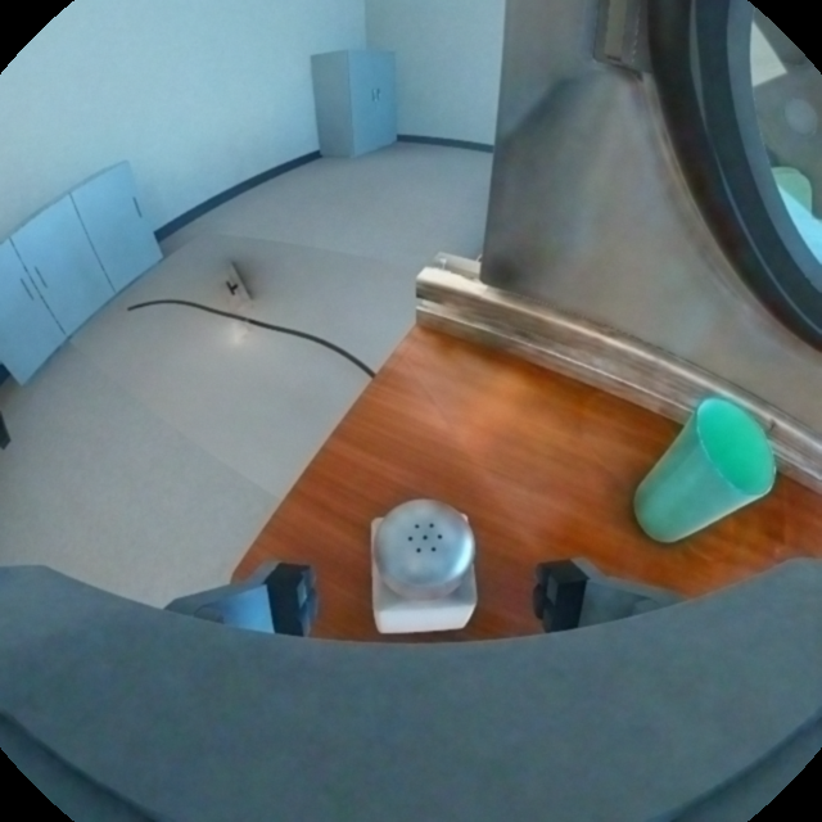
[request] Relative to the TCP, is the turquoise cup @ column 674, row 506 off to the right? Yes or no?
[reply] yes
[request] is the gripper right of the spot at pixel column 750, row 525
Yes or no?
[reply] no
[request] Left or right of the claw is the spot at pixel column 519, row 450? Reply in plain English.
[reply] right
[request] Project the fingertip-to-turquoise cup @ column 674, row 506 vector onto the approach axis: how long is it in metres? No need to be exact. Reply in plain English.
[reply] I'd say 0.03 m.
